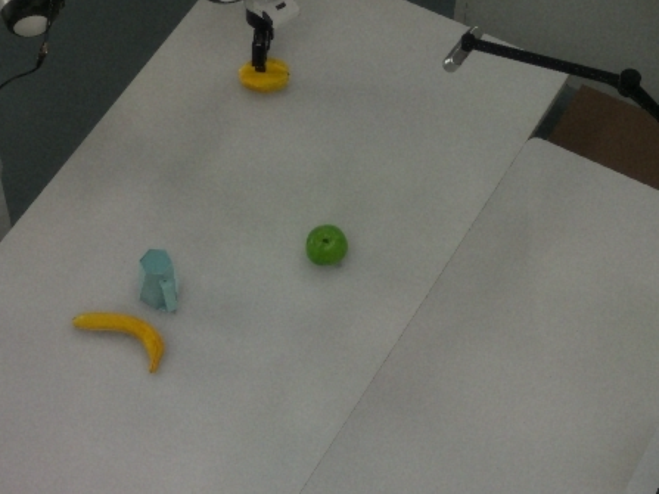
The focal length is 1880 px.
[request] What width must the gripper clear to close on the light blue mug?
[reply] I'd put it at 8 cm.
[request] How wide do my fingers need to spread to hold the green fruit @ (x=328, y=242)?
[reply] About 8 cm, judging by the image.
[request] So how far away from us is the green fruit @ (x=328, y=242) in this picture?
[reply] Depth: 368 cm.
